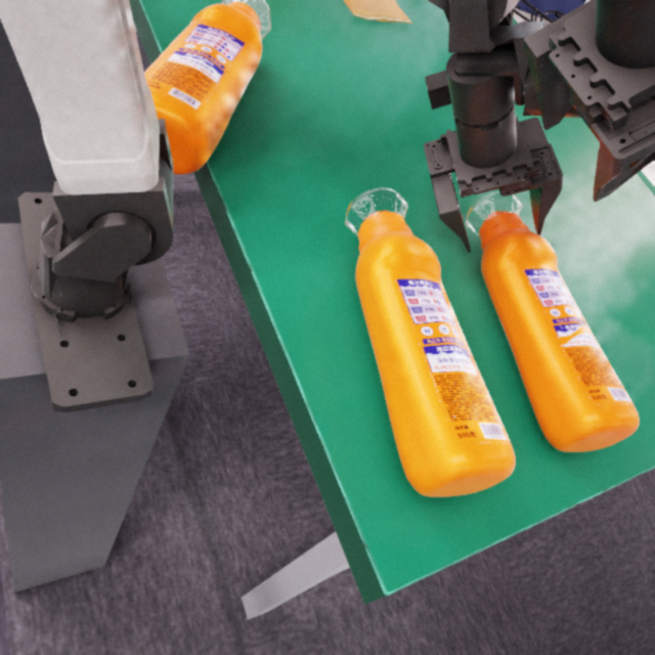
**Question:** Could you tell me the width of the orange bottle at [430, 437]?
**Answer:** 84 mm

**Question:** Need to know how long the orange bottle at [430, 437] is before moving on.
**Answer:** 268 mm

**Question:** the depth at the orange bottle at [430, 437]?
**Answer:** 433 mm

